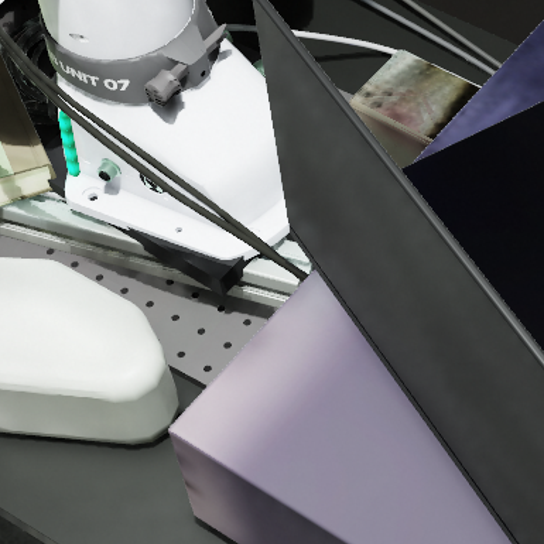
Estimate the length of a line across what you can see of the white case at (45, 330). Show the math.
Actual size ≈ 13.0 cm
Edge pixels: (35, 435), (52, 260)
Size in the image = √((52 - 35)² + (435 - 260)²) = 176 px
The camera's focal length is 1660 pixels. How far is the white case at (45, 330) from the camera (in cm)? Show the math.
Distance = focal length · actual size / size in the image = 1660 · 13.0 / 176 = 122.6 cm
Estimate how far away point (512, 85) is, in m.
1.260
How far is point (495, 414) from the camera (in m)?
0.946
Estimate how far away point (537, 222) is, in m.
1.167
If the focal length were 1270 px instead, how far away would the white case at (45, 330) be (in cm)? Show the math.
Distance = focal length · actual size / size in the image = 1270 · 13.0 / 176 = 93.8 cm
